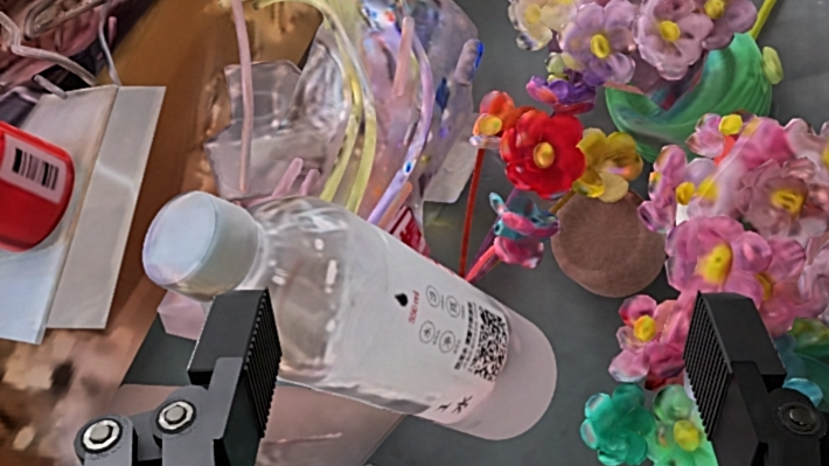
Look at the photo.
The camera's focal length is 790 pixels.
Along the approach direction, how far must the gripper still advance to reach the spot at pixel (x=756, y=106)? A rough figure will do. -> 21 centimeters
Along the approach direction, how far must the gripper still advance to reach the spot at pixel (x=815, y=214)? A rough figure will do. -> 11 centimeters
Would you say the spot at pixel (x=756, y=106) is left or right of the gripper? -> Right
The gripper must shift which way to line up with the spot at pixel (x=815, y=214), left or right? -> Right
